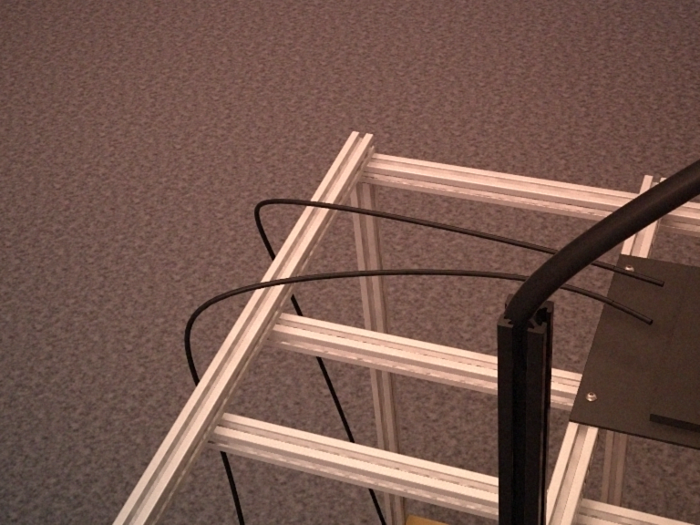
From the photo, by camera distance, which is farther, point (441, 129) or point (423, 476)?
point (441, 129)

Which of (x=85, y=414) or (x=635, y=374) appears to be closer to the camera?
(x=635, y=374)

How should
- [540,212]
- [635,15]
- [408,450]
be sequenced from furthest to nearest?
[635,15], [540,212], [408,450]

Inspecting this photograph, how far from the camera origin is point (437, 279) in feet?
6.043

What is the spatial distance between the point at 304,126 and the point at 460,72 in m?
0.326

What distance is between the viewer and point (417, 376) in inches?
34.58

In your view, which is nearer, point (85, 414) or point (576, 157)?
point (85, 414)

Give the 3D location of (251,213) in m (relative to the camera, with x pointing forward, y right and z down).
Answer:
(2.003, -0.167, -0.082)

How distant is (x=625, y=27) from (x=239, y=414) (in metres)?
1.172

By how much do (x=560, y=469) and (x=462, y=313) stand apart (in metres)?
1.026

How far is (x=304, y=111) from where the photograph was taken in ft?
7.261

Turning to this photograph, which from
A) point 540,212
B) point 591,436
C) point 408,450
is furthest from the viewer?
point 540,212

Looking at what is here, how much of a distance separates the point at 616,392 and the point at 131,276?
4.049 feet

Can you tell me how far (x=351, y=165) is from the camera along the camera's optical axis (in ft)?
3.328

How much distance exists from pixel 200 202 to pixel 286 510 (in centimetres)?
67.6

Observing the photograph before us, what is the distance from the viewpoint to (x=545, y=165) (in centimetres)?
203.0

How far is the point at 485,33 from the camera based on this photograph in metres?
2.361

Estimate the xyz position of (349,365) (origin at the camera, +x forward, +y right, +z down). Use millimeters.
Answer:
(1723, -1, 149)

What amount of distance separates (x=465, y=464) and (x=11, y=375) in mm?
693

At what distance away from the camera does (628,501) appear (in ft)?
4.936

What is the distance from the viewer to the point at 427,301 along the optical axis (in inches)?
71.16

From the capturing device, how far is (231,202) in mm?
2029

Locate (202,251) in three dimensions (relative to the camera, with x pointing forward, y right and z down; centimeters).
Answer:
(194.1, -24.0, -1.9)
